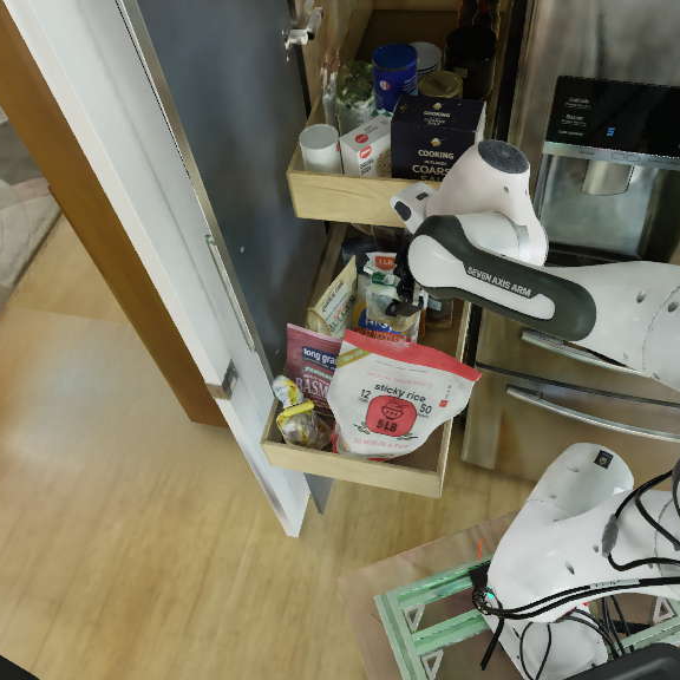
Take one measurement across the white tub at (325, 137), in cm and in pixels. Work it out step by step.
Actual span ≈ 6.4 cm
Edges: (302, 152), (339, 148)
Span in pixels = sqrt((339 - 302)^2 + (152 - 148)^2) = 37 px
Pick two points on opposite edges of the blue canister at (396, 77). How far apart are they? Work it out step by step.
Actual span ≈ 7.2 cm
Edges: (373, 77), (416, 77)
Span in pixels = 416 - 373 = 43 px
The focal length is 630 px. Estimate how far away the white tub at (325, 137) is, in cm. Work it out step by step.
Distance = focal length * actual span / span in pixels = 630 * 6.4 / 37 = 109.0 cm
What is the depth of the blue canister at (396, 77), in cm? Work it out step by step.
Distance = focal length * actual span / span in pixels = 630 * 7.2 / 43 = 105.5 cm
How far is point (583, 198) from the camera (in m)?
1.20
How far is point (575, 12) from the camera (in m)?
0.81
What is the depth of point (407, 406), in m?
1.04
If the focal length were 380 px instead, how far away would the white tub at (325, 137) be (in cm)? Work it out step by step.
Distance = focal length * actual span / span in pixels = 380 * 6.4 / 37 = 65.7 cm
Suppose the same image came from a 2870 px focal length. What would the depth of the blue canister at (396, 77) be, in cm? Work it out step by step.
Distance = focal length * actual span / span in pixels = 2870 * 7.2 / 43 = 480.6 cm
